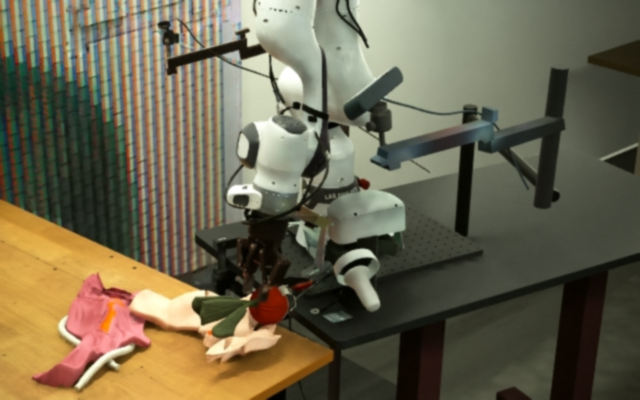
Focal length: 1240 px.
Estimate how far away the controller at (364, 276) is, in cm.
258.6
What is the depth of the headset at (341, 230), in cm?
261.2
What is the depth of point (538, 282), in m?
2.687
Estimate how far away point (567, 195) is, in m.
3.154
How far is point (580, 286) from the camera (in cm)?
322.4
